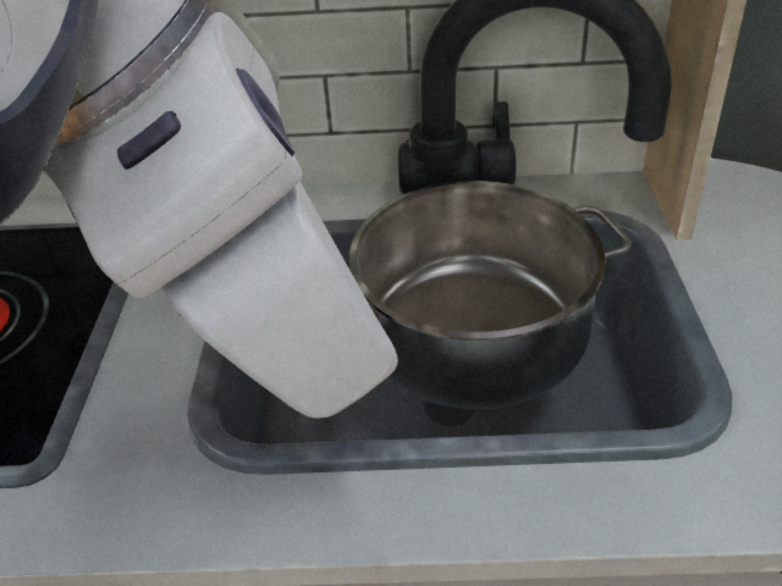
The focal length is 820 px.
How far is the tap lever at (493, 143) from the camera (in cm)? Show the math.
True size ≈ 2.1 cm
Edges: (476, 144), (513, 142)
Size in the image = √((513 - 476)² + (144 - 142)²) = 37 px
Depth = focal length · true size / size in the image = 820 · 2.1 / 37 = 46.5 cm
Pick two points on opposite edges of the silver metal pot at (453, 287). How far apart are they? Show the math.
True size ≈ 11.8 cm
Edges: (348, 257), (591, 327)
Size in the image = √((591 - 348)² + (327 - 257)²) = 253 px
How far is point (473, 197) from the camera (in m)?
0.44
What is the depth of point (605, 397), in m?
0.45
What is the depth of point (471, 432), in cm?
43.7
